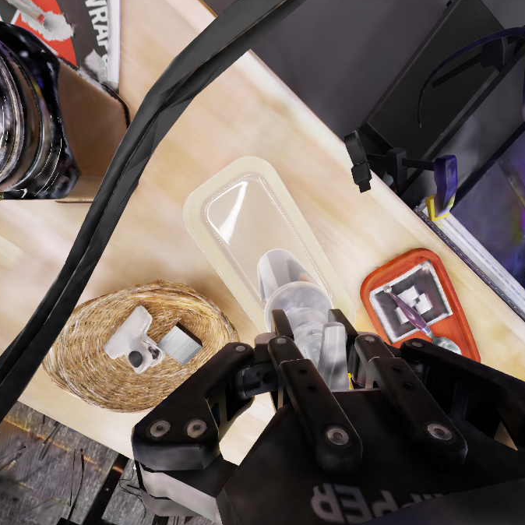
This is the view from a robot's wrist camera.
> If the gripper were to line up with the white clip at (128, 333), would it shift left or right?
Confirmed: left.
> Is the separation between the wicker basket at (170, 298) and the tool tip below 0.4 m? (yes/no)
Yes.
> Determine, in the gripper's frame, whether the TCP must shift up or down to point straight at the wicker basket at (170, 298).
Move down.
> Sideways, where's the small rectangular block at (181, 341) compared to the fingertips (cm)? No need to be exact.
Around 12 cm to the left.
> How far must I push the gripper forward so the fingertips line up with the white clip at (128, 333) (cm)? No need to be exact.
That'd be 18 cm.
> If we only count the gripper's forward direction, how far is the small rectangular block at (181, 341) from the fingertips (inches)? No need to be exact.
That'd be 7 in.
